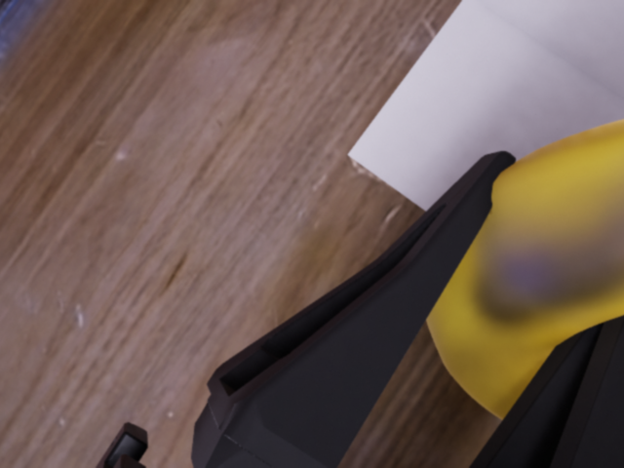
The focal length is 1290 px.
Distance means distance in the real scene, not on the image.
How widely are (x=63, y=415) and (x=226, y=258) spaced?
0.09 m

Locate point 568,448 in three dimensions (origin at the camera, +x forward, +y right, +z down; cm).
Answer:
(24.2, 4.8, 4.0)

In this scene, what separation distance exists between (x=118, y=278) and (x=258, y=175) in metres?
0.07

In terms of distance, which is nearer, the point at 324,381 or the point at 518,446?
the point at 324,381

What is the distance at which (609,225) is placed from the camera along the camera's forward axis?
0.22m

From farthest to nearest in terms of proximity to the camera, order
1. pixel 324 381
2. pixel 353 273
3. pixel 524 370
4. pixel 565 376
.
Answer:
pixel 353 273, pixel 524 370, pixel 565 376, pixel 324 381

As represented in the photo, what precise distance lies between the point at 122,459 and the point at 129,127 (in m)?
0.31

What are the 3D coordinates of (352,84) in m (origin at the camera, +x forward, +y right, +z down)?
(0.514, 0.016, -0.060)

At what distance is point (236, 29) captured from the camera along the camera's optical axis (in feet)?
1.73

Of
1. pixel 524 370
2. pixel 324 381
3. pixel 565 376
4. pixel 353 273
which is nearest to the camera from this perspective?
pixel 324 381

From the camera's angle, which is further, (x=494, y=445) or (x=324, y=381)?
(x=494, y=445)

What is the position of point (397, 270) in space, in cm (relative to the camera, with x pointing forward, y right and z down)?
(24.2, 1.6, 0.7)

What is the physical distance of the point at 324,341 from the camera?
22.8 cm

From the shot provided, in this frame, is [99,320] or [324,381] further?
[99,320]

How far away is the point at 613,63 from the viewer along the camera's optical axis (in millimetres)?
489

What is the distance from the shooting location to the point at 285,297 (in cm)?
50.7

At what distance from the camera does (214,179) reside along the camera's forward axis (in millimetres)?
520

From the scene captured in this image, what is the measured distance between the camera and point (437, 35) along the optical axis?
0.51 m

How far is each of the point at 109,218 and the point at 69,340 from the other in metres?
0.05

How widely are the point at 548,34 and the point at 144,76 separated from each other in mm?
164

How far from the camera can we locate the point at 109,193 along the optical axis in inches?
20.75

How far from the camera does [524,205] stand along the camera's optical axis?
23.8cm

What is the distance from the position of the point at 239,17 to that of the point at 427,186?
0.11 m
